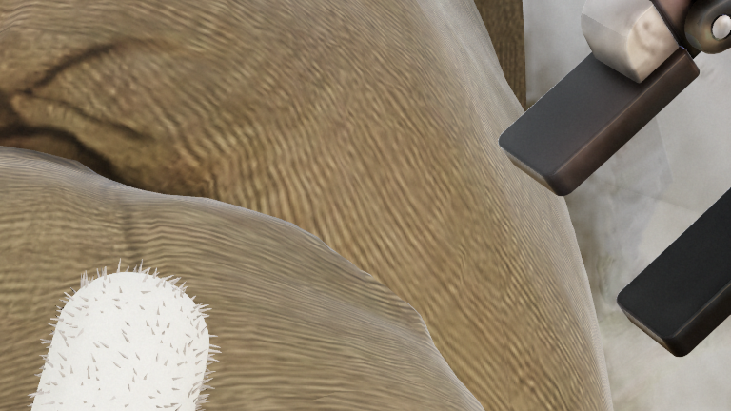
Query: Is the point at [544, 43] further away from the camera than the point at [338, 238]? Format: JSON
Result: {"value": true}
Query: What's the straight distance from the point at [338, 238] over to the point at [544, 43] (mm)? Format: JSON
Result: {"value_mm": 306}
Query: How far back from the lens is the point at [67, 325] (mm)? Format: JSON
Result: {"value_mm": 504}
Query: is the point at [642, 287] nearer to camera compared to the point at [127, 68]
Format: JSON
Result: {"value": true}
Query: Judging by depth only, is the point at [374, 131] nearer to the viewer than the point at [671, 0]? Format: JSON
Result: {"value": false}
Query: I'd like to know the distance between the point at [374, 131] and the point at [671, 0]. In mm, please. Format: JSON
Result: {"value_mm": 331}
